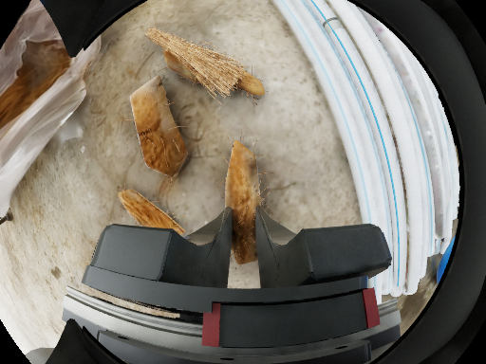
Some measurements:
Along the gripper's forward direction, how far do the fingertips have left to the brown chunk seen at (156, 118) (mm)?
Around 35 mm
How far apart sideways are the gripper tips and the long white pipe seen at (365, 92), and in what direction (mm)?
Right by 99 mm
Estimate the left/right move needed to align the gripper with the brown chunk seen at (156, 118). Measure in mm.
Left by 66 mm
